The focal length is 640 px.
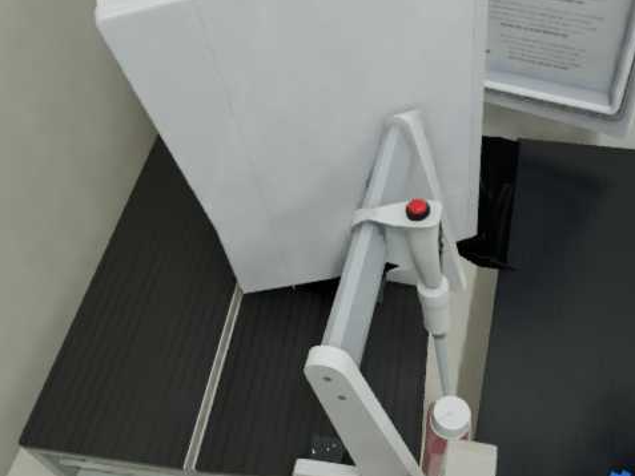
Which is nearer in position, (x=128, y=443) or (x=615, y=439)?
(x=615, y=439)

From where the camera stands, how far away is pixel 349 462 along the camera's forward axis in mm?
659

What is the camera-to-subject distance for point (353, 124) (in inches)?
24.07

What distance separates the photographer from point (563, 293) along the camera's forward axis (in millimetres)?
768

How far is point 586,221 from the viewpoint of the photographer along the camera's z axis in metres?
0.838

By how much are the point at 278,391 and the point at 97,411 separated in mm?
206

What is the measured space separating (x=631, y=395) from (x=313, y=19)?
51.5 centimetres

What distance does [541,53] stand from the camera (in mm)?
846

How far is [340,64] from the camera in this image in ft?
1.839

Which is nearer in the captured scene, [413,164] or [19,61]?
[413,164]

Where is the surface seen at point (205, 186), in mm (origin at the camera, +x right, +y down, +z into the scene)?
(-106, -48, 627)

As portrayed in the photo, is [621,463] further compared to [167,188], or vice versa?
[167,188]

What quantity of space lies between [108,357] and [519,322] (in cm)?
49.5

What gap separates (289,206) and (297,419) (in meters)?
0.234

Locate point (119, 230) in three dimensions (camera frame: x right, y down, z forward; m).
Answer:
(-0.273, -0.009, 0.911)

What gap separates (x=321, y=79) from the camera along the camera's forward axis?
567 mm

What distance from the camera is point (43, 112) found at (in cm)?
86.1
